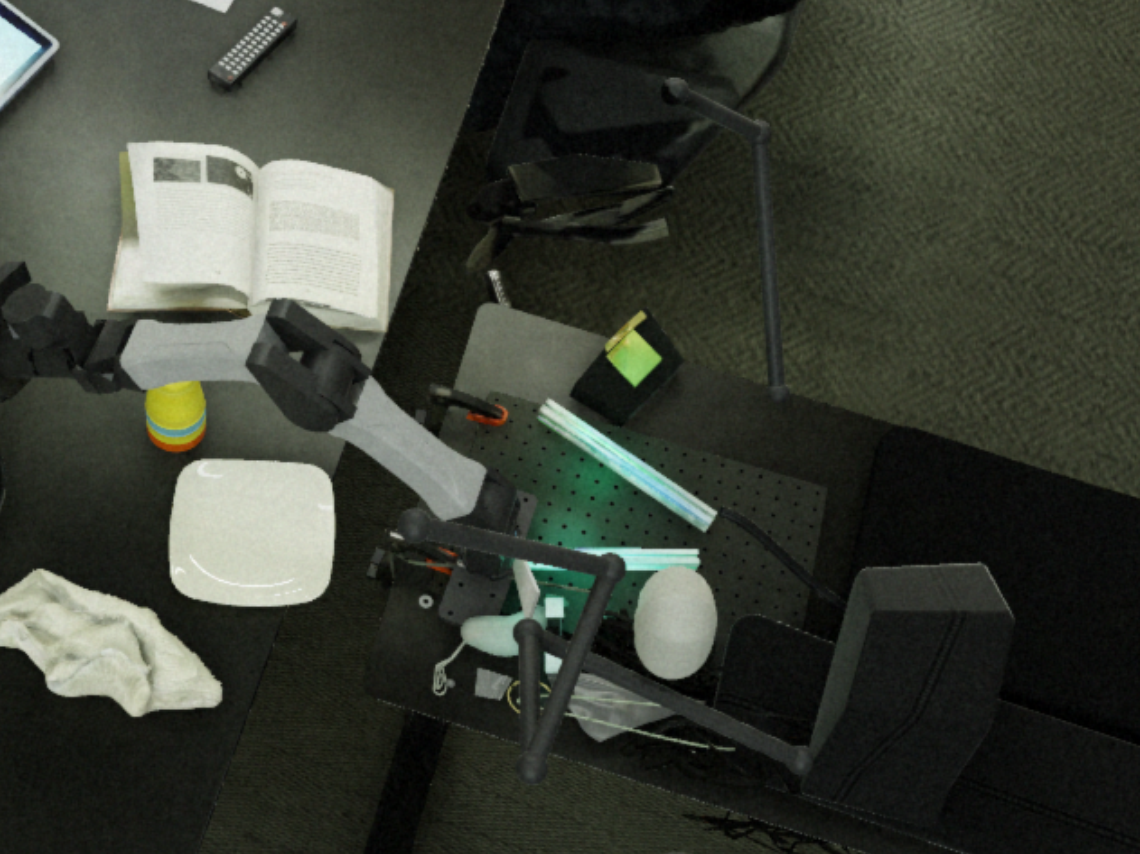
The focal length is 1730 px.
Give your best guess for how wide the white plate at <219, 555> is. [meters] Leave out the unit.

0.21

Of the white open book at <320, 239> and the white towel, which one is farther from the camera?

white open book

What's the distance from my viewpoint to the white plate at <219, 555> in meters? Leave out the unit.

2.23

